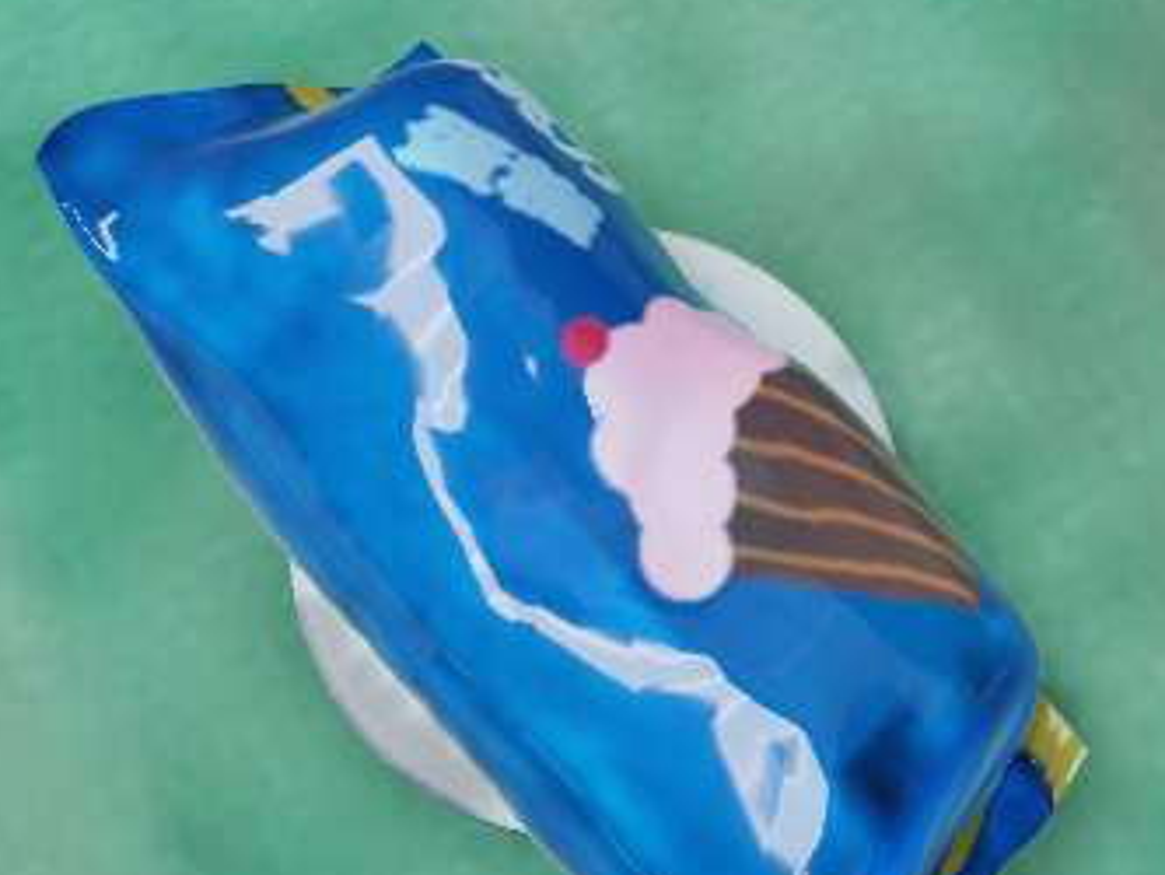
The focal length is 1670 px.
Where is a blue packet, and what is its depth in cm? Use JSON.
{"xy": [704, 757], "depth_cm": 13.8}
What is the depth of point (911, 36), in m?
0.21
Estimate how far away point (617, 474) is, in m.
0.15
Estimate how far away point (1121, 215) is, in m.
0.20
